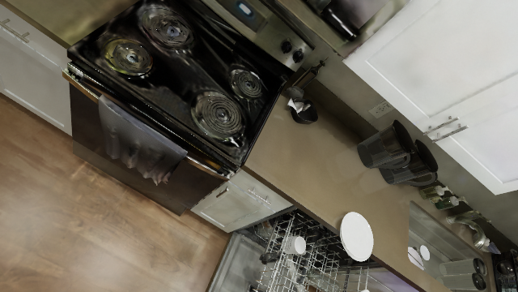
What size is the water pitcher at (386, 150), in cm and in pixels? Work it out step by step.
Physical size ≈ 21.2 cm
Edges: (376, 133), (399, 169)
Size in pixels = √((399 − 376)² + (169 − 133)²) = 43 px
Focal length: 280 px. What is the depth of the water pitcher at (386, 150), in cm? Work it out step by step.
Depth = focal length × physical size / size in pixels = 280 × 21.2 / 43 = 138.0 cm
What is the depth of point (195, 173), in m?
1.31
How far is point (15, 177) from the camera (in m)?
1.51
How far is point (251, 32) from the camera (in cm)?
129.0
